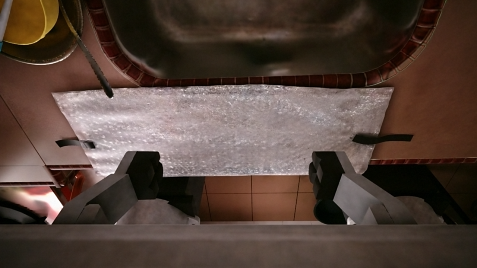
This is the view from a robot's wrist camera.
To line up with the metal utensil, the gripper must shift left.
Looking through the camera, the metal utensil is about 314 millimetres away.
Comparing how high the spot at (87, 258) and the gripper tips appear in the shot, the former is lower.
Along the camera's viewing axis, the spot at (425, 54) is 338 millimetres out.
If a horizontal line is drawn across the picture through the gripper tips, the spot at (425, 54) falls above it.
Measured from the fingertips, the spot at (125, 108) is 317 millimetres away.
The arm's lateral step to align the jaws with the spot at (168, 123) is 112 millimetres left.
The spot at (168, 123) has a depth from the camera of 404 millimetres.
